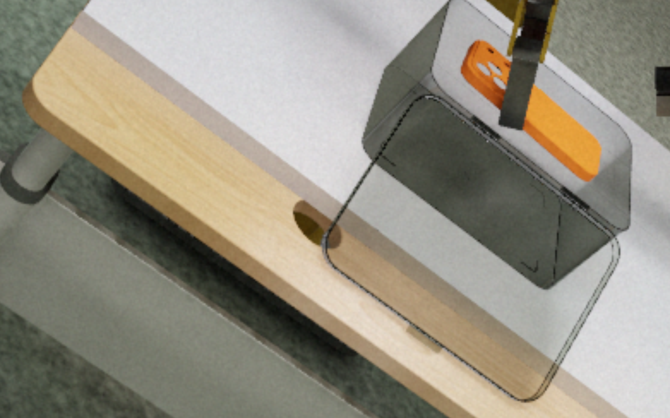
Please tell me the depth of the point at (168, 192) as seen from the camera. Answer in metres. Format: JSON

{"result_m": 1.05}

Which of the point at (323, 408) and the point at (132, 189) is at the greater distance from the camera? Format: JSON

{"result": "point at (323, 408)"}

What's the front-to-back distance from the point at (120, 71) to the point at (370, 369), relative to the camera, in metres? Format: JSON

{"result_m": 0.97}

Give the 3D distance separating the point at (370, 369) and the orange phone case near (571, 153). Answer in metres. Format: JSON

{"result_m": 0.93}

